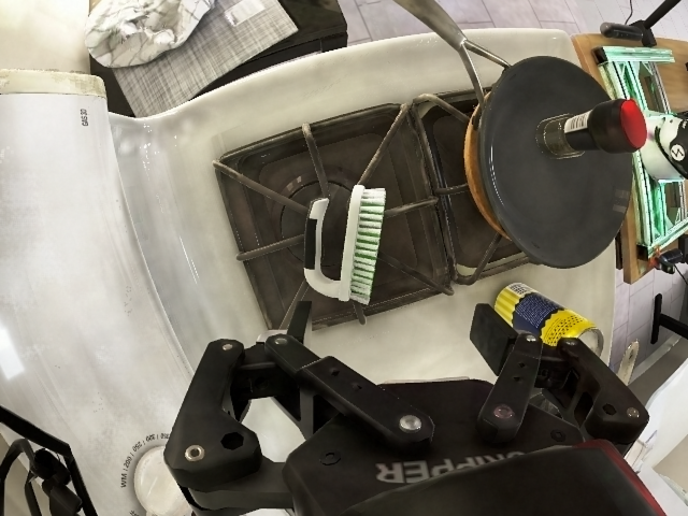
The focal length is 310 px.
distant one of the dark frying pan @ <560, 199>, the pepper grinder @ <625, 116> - The dark frying pan
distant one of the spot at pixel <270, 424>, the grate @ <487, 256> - The spot at pixel <270, 424>
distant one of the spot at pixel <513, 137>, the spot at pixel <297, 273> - The spot at pixel <297, 273>
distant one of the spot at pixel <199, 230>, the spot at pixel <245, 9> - The spot at pixel <245, 9>
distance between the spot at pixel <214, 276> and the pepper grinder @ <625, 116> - 42 centimetres
